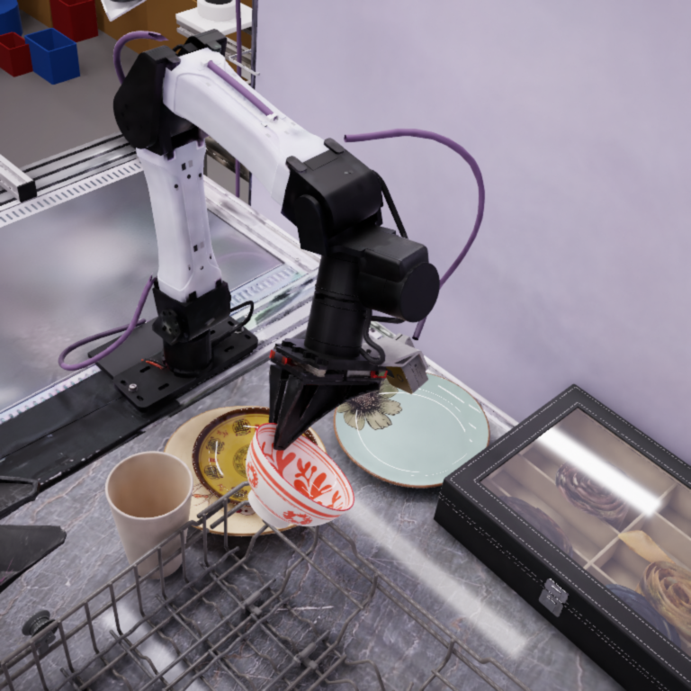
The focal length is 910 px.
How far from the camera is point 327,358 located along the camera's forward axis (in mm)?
862

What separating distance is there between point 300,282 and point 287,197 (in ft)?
1.756

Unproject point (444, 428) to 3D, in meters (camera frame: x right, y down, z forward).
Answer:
(0.128, 0.108, 1.180)

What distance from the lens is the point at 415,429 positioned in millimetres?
1174

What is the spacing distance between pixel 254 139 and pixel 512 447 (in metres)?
0.474

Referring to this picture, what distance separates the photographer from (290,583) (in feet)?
3.291

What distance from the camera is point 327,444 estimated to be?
115.4 cm

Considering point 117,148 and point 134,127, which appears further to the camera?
point 117,148

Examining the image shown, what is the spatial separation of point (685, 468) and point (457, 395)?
0.975ft

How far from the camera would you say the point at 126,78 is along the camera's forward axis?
36.34 inches

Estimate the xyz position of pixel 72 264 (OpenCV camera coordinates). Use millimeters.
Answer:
(-408, -120, 1360)

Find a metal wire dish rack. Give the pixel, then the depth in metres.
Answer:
(39, 623), 0.849 metres

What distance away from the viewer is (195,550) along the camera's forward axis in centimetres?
102.4

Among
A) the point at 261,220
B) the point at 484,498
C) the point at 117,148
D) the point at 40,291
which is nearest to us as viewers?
the point at 484,498

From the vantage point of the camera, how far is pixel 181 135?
100.5 cm

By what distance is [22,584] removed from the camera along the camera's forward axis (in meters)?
0.974

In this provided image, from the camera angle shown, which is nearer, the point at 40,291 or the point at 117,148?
the point at 40,291

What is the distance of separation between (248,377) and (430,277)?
1.494ft
